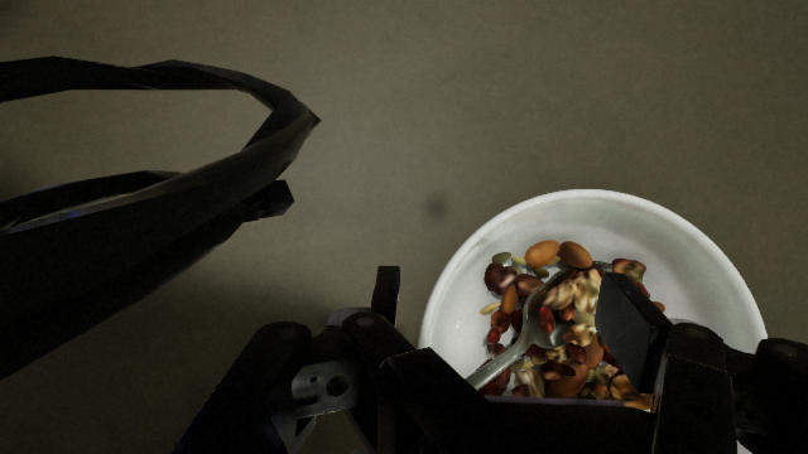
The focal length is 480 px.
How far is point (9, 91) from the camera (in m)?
0.06
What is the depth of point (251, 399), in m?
0.09
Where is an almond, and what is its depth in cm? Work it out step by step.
Location: (578, 260)
Edge pixels: (559, 247), (592, 263)
Span in the image = √((592 − 559)² + (263 − 247)²) = 37 px
Physical span ≈ 1.9 cm
Distance from the camera = focal length × physical span ÷ span in the image = 480 × 1.9 ÷ 37 = 24.6 cm
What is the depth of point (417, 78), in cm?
29.8
